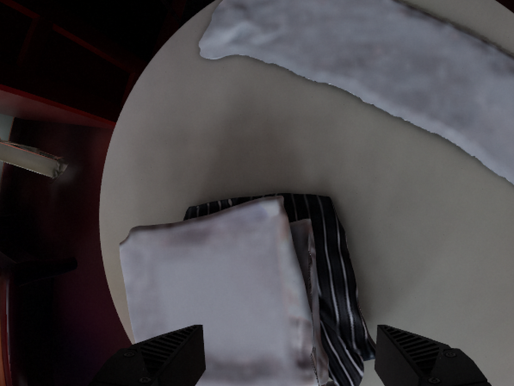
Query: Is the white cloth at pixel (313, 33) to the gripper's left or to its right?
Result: right
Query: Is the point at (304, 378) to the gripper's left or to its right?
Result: right
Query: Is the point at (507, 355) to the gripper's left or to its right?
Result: right
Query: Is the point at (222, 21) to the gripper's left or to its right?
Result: left
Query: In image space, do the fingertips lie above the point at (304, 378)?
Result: yes
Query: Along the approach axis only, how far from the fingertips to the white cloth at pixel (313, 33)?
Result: 20.1 cm
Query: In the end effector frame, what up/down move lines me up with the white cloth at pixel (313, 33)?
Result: up by 32.0 cm
